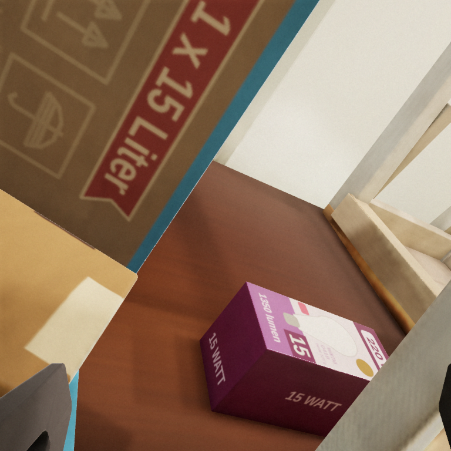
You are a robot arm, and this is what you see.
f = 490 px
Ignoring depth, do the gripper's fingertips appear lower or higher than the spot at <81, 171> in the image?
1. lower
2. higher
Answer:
1
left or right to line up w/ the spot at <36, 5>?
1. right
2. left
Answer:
2
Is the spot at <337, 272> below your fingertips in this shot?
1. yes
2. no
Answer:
2
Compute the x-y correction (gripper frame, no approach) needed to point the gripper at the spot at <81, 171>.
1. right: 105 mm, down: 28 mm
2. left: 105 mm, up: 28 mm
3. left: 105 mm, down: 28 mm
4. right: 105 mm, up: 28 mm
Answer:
3
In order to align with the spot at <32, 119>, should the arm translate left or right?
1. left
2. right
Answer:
1
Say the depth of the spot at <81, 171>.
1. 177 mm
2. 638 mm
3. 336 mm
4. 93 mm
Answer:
3
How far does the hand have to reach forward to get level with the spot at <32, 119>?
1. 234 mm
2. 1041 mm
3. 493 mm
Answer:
1
